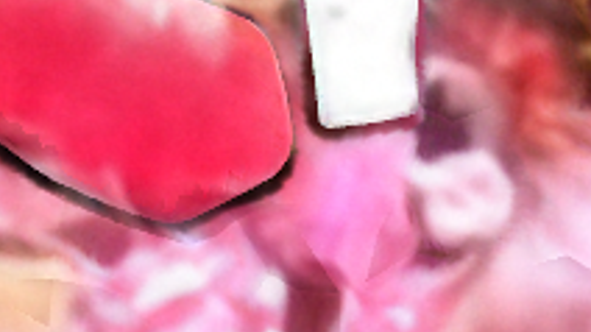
(1) If you measured straight from point column 416, row 68 to the red rounded polygon at pixel column 6, row 71 with a ruler, what would you get, in centimetres?
Solution: Around 12.2 centimeters.
(2) How far back from the lens is the red rounded polygon at pixel column 6, row 71, in centimetres?
Solution: Around 46.7 centimeters.
(3) What's the range from the camera to point column 383, row 313, in centimetres?
Solution: Around 48.0 centimeters.
(4) Determine the distance from point column 561, row 107 to point column 263, row 185. I need it in centimetres.
Solution: Around 10.2 centimeters.
